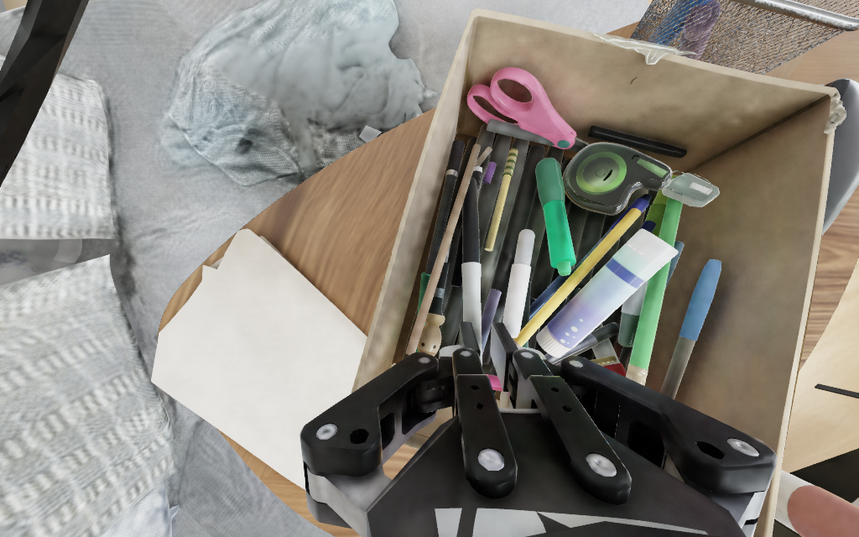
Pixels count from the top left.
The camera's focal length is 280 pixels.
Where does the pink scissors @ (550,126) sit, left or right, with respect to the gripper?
right
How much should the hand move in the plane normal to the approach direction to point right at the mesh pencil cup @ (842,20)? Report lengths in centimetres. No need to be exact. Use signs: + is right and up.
[19, 17]
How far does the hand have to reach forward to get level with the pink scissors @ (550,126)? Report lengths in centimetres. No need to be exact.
6
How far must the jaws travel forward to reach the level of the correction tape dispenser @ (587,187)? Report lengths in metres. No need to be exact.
0.05
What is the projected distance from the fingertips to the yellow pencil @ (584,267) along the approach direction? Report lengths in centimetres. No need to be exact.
2
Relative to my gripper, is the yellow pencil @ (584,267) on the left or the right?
right
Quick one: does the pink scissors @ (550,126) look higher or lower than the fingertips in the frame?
Higher.
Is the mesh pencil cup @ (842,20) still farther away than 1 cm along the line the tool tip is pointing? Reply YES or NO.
YES.
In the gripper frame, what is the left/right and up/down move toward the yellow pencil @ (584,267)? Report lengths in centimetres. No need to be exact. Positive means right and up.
[7, 4]
